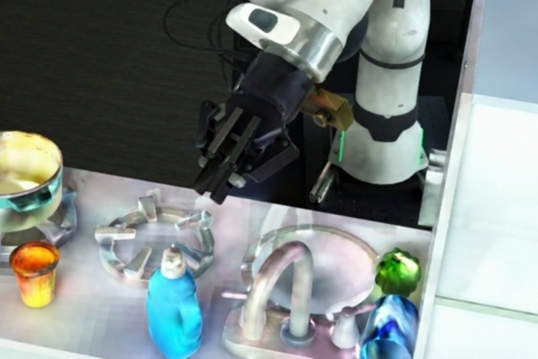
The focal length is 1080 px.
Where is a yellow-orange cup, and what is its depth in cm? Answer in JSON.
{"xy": [35, 287], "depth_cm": 114.1}
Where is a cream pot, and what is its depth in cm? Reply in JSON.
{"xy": [7, 184], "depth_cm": 128.7}
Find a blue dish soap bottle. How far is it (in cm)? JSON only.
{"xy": [179, 309], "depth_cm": 106.2}
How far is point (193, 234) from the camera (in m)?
1.279
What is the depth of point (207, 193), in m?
1.345
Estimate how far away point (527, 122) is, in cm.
87.1
